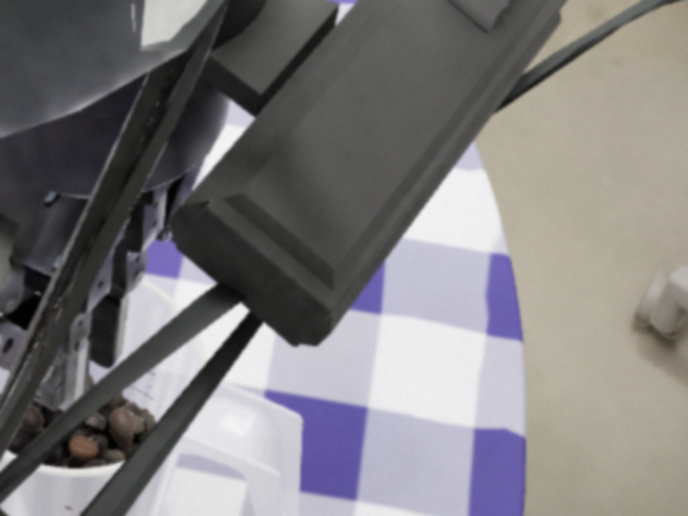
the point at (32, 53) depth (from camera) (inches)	11
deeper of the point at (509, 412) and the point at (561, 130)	point at (561, 130)
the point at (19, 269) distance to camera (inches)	18
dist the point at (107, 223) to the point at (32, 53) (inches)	4
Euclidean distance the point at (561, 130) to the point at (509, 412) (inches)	46
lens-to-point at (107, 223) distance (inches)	14
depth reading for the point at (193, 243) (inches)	15
